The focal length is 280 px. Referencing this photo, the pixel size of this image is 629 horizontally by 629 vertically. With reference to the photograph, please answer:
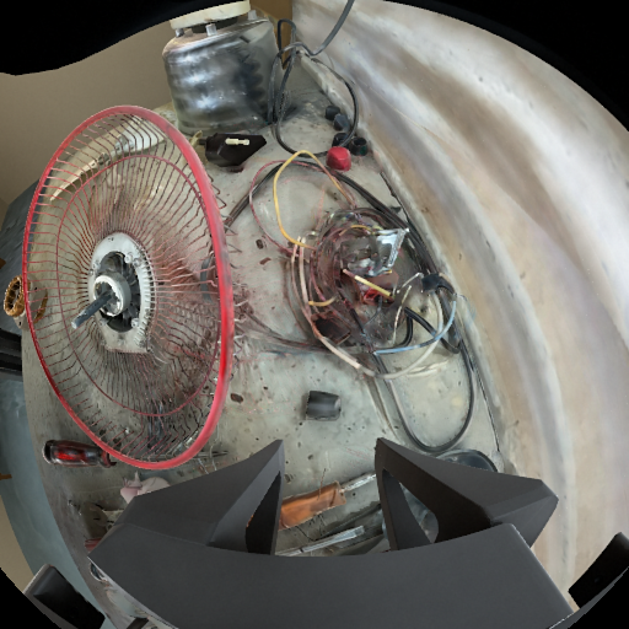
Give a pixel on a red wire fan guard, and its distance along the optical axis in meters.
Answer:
(129, 321), 0.207 meters

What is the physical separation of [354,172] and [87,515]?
501 mm

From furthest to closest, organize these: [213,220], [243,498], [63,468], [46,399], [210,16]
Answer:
[46,399] → [63,468] → [210,16] → [213,220] → [243,498]

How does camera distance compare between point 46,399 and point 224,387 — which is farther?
point 46,399

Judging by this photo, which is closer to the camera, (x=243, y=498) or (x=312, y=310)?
(x=243, y=498)

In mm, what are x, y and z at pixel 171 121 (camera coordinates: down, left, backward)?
(-301, 223, -320)

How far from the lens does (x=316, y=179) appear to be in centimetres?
28.3

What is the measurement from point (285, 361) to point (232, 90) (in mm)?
314

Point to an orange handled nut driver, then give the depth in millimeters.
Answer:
(329, 499), 184 millimeters

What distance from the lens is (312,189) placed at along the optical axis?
0.279m

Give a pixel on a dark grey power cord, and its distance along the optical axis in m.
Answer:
(294, 50), 0.229 m

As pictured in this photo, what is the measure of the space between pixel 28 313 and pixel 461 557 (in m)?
0.369

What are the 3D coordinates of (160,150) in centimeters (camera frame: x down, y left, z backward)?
(-23.5, 22.1, -30.8)

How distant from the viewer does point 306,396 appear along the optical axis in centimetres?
22.2

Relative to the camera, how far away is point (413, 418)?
0.216m

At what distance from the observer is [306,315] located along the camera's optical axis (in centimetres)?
22.1

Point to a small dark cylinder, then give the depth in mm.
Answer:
(318,404), 201 mm

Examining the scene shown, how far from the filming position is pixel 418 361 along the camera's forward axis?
188 millimetres

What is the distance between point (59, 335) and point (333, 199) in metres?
0.360

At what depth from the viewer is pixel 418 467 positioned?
0.063m

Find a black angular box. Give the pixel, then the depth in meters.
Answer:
[224,154], 0.255 meters

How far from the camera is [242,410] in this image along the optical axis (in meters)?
0.218
